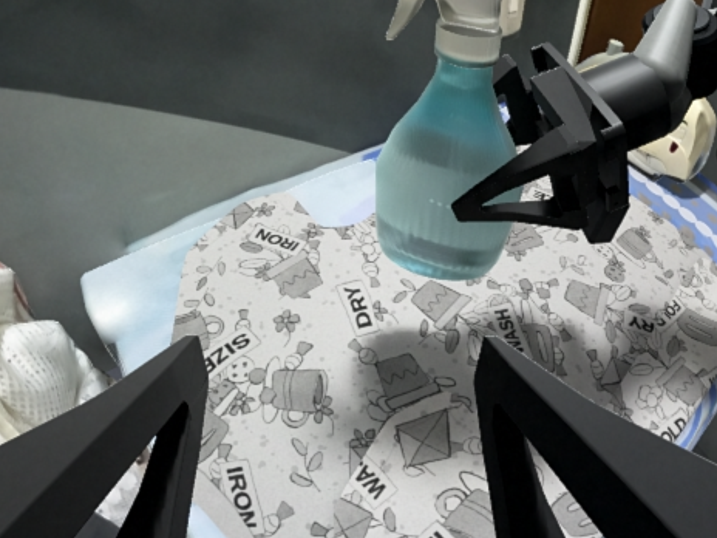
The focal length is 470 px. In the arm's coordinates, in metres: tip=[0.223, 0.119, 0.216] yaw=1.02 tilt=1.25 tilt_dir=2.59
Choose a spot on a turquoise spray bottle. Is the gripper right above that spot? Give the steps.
Turquoise spray bottle: at (461, 104)
Spot straight below the gripper: (343, 523)
Error right in the picture ≈ 0.062 m
Error up in the picture ≈ 0.160 m
Picture right, in the arm's axes = (cos(yaw), sin(yaw)) = (cos(1.02), sin(1.02)) = (0.523, 0.852)
Picture up, in the arm's axes = (-sin(yaw), cos(yaw)) = (-0.852, 0.523)
Move = error right × picture right + error up × picture up = 0.062 × (0.523, 0.852) + 0.160 × (-0.852, 0.523) = (-0.104, 0.137) m
Goal = tip + move = (0.223, 0.119) + (-0.104, 0.137) = (0.119, 0.256) m
Length of the move = √((-0.104)² + 0.137²) = 0.172 m
Lined up (within 0.02 m)? 0.172 ≥ 0.02, so no
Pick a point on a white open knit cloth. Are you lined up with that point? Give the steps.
White open knit cloth: at (64, 377)
Spot straight below the gripper: (343, 523)
Error right in the picture ≈ -0.287 m
Error up in the picture ≈ 0.124 m
Picture right, in the arm's axes = (cos(yaw), sin(yaw)) = (cos(1.02), sin(1.02)) = (0.523, 0.852)
Picture up, in the arm's axes = (-sin(yaw), cos(yaw)) = (-0.852, 0.523)
Move = error right × picture right + error up × picture up = -0.287 × (0.523, 0.852) + 0.124 × (-0.852, 0.523) = (-0.256, -0.180) m
Goal = tip + move = (0.223, 0.119) + (-0.256, -0.180) = (-0.033, -0.061) m
Length of the move = √((-0.256)² + (-0.180)²) = 0.313 m
Lined up (within 0.02 m)? 0.313 ≥ 0.02, so no
